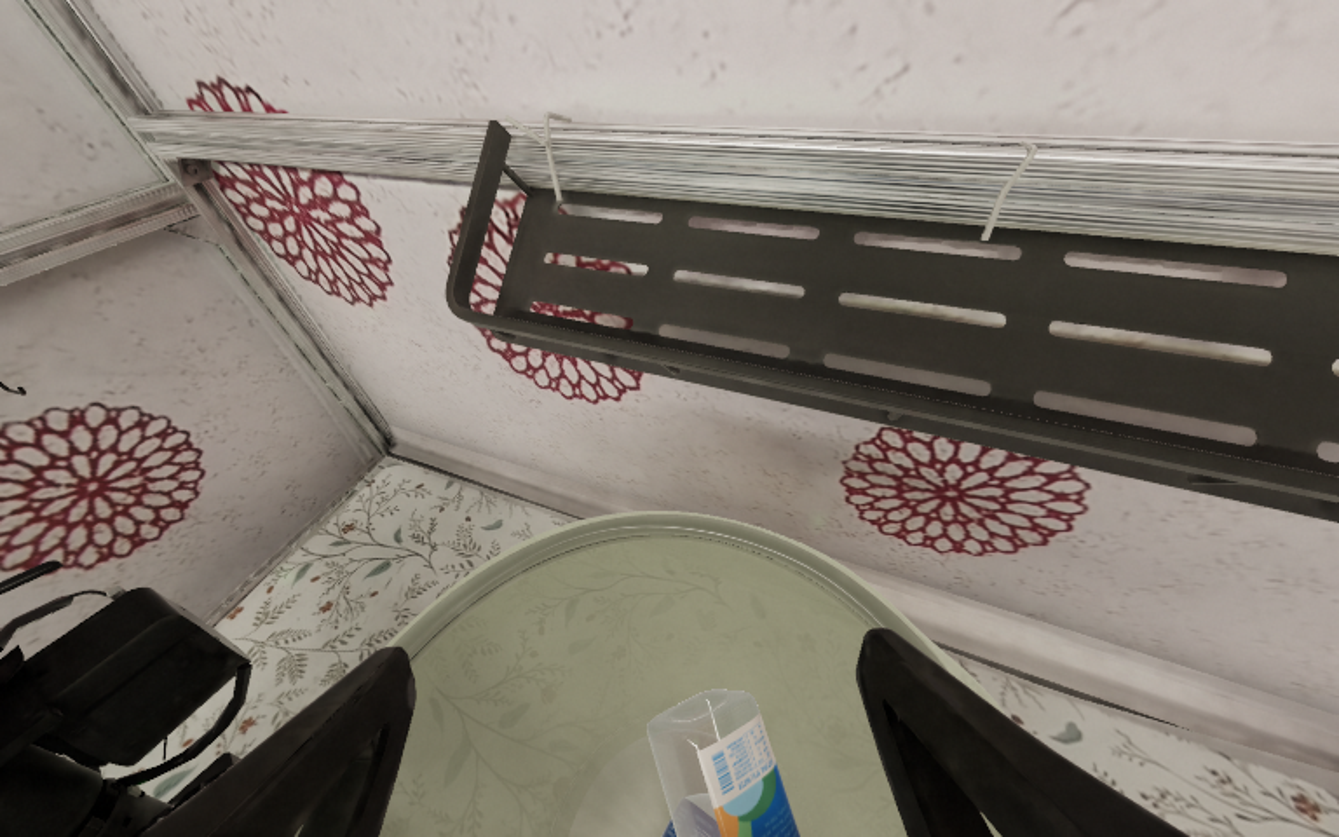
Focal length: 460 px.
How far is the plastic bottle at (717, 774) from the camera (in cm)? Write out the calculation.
Actual size: about 7.2 cm
Opposite edges: (664, 792), (773, 756)
Size in pixels = sqrt((773 - 664)^2 + (792 - 756)^2) = 115 px
Distance = focal length * actual size / size in pixels = 460 * 7.2 / 115 = 28.8 cm
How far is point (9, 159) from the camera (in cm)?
36.9
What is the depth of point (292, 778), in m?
0.061
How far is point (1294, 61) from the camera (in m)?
0.168
